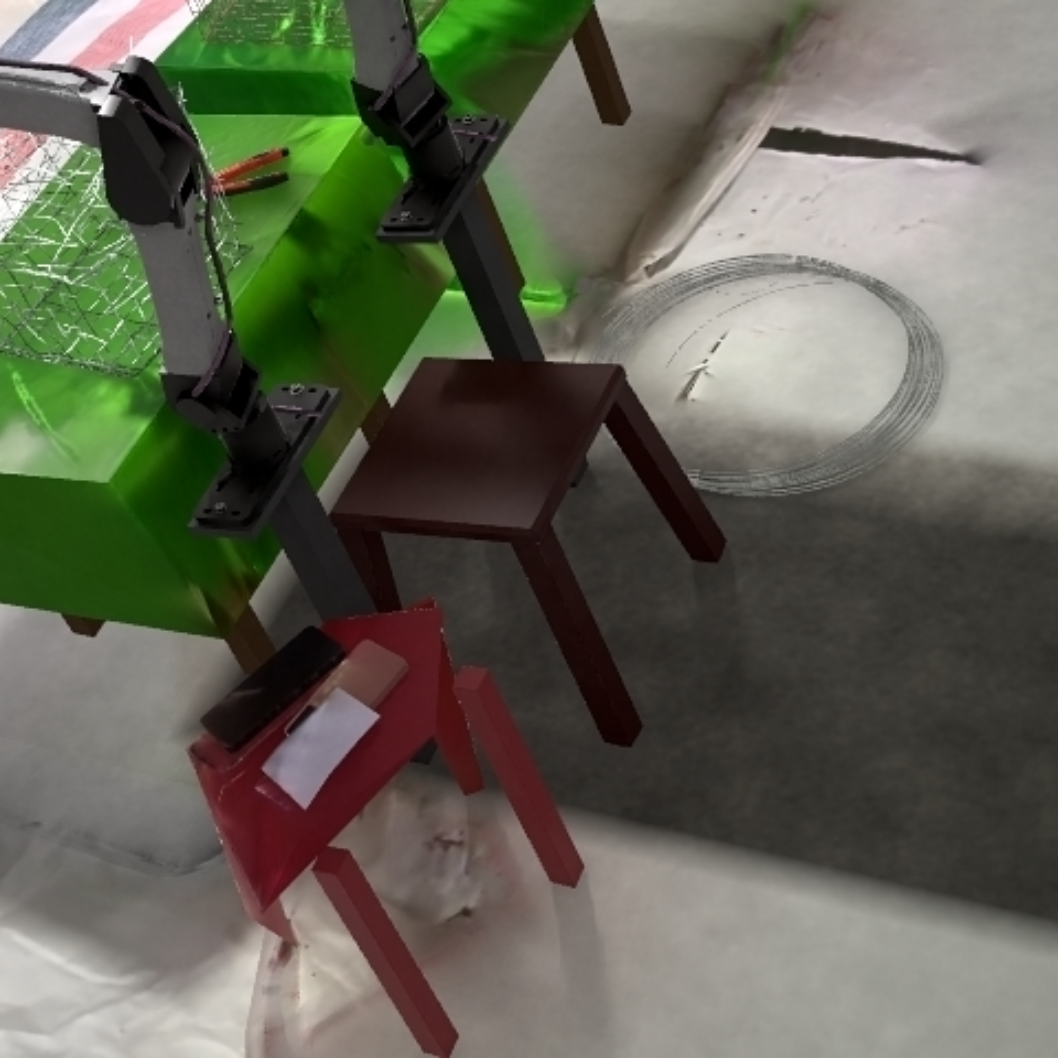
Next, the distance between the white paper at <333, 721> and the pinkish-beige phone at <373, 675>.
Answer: Approximately 0.2 feet.
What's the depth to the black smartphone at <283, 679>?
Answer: Approximately 7.6 feet.
